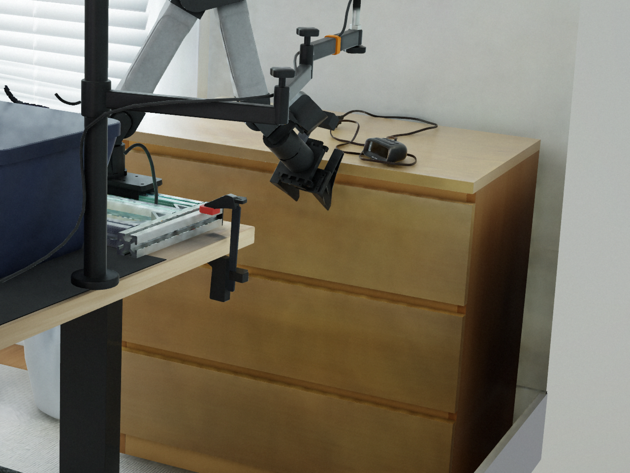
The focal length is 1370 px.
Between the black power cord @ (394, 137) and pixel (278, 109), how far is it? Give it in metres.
The 3D distance between pixel (278, 109) and the black power cord @ (394, 137) comes to 1.04 meters.

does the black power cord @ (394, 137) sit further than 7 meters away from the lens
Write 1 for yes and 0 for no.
0

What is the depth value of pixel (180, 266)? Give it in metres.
The distance from the camera to pixel (180, 266) is 2.23 meters.

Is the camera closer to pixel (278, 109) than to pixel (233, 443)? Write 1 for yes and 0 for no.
1

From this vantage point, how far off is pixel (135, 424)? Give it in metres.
Along the camera's viewing axis, pixel (135, 424) is 3.11 meters out.

